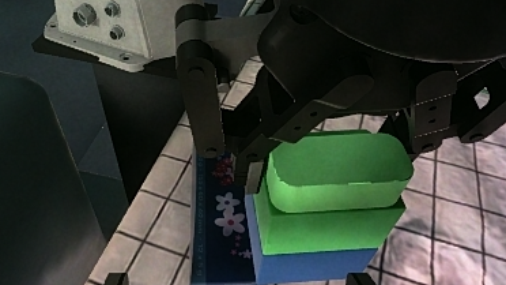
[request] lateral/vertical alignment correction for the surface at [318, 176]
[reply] Move the gripper 1.4 in right and 1.6 in up.
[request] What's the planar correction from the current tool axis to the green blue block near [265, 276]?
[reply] The in-plane displacement from the gripper axis to the green blue block near [265, 276] amounts to 0.9 in right and 1.3 in down.
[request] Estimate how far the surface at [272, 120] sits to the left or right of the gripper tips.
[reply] Just about 0.5 in right.
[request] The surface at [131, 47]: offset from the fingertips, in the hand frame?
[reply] You'd move 4.2 in left, 3.6 in up and 14.6 in forward.
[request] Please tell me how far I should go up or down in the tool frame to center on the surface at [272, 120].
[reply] For the arm to point straight at the surface at [272, 120], its up/down shift in the end effector's frame is 2.6 in up.
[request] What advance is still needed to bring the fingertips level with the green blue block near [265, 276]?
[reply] 2.3 in more.
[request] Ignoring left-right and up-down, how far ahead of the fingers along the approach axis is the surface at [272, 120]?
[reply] About 0.3 in.
